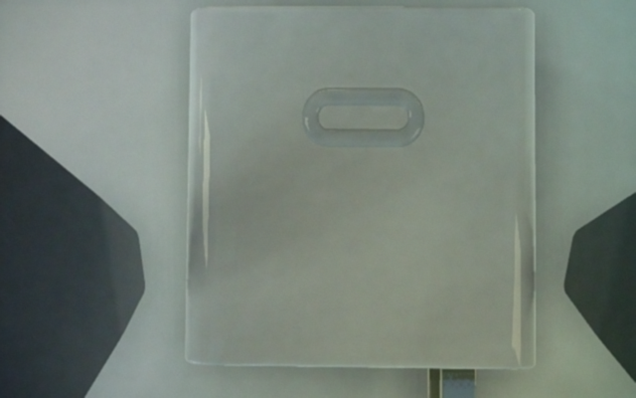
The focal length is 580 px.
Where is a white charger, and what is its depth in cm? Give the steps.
Position in the image: (310, 255)
Edge pixels: (360, 367), (363, 6)
Size in pixels = √((363 − 360)² + (367 − 6)²) = 361 px
Physical size ≈ 5.9 cm
Depth = focal length × physical size / size in pixels = 580 × 5.9 / 361 = 9.5 cm
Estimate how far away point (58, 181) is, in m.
0.070
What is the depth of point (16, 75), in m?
0.125
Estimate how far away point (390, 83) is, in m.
0.096
